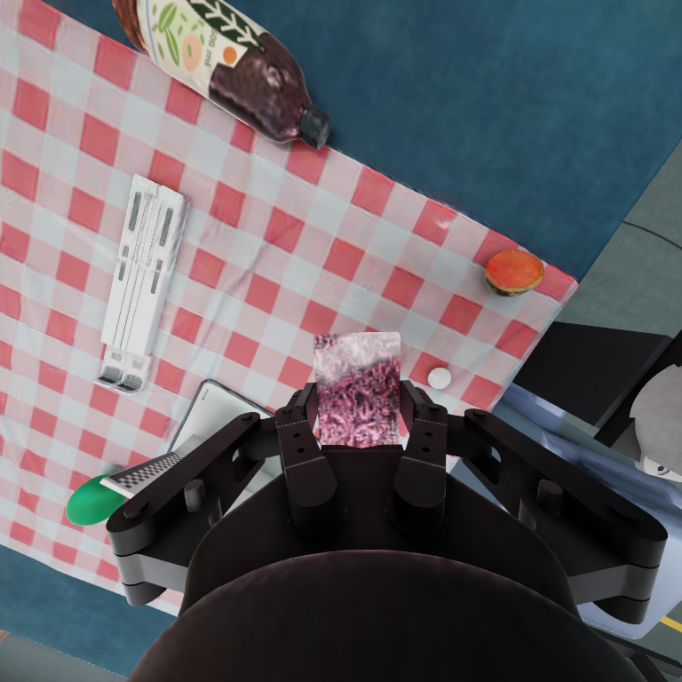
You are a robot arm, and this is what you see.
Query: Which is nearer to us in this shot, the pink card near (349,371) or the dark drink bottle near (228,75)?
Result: The pink card
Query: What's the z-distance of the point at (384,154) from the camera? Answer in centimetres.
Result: About 25.2 centimetres
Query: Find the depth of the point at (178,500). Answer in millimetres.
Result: About 66 millimetres
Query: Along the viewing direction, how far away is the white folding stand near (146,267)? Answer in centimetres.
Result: About 27.7 centimetres
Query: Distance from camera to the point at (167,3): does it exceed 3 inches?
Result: Yes
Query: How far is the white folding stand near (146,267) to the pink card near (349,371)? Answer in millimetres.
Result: About 300 millimetres
